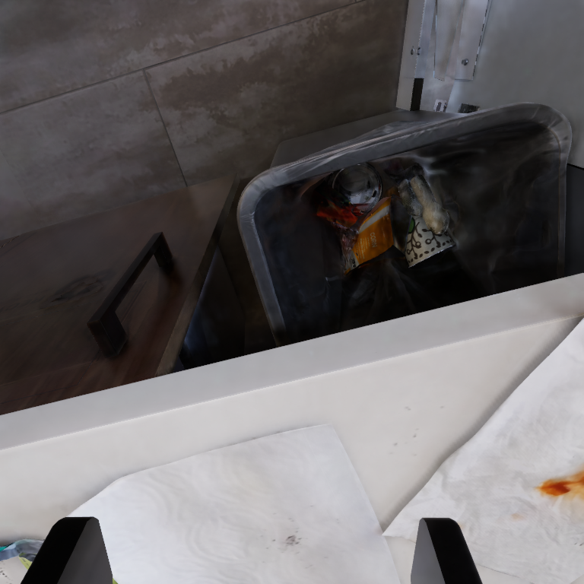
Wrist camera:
> Tell me the distance from the viewpoint to the orange snack bag at pixel column 380, row 224. [centimetres] Just the number.
72.2
> Check whether the distance from the camera to the spot at column 3, row 557 is below 60 centimeters.
yes
> Give the 3D distance separating the spot at column 3, row 557 and the orange snack bag at pixel column 380, row 224. [centimetres] Just the number.
61.0
> The spot at column 363, row 515 is less than 10 centimeters from camera, true?
no
> Let me know the depth of the spot at column 552, row 88. [centimetres] Just the number.
57.1
